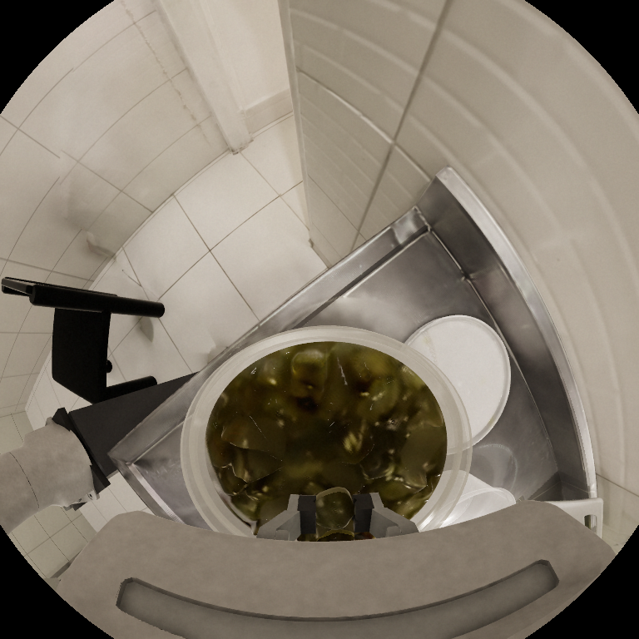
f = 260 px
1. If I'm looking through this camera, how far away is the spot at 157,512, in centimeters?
Somewhere near 28.9 cm.
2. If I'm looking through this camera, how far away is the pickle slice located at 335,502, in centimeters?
Somewhere near 11.4 cm.
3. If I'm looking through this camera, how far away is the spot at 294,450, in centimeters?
Somewhere near 16.2 cm.
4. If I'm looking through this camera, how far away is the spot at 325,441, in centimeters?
Somewhere near 16.2 cm.
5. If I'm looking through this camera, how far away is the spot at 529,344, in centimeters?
Somewhere near 25.7 cm.
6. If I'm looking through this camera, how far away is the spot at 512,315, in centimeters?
Somewhere near 26.2 cm.
